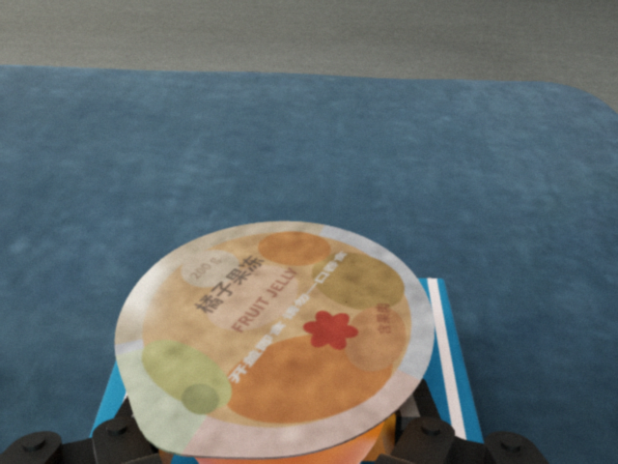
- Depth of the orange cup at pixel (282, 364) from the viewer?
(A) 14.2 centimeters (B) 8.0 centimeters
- (A) 14.2 centimeters
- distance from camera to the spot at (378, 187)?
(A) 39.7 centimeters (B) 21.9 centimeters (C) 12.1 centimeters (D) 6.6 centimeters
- (A) 39.7 centimeters
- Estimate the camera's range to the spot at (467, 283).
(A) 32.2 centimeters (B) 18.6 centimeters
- (A) 32.2 centimeters
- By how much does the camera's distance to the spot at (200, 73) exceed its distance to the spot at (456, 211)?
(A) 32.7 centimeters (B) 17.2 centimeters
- (B) 17.2 centimeters
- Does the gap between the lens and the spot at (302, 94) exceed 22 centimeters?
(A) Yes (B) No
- (A) Yes
